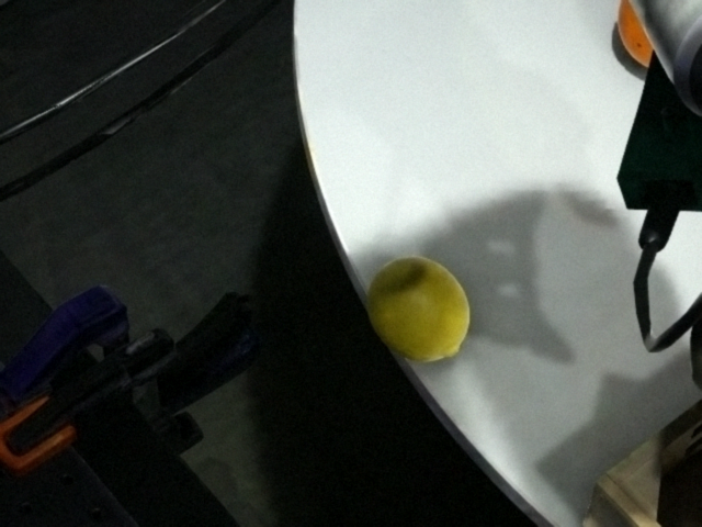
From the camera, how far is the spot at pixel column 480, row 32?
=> 46.6in
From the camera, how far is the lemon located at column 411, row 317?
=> 39.8in
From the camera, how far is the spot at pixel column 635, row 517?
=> 37.1in
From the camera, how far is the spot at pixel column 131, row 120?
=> 29.8in
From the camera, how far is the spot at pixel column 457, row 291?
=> 40.3in
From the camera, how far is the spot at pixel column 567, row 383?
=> 41.2in
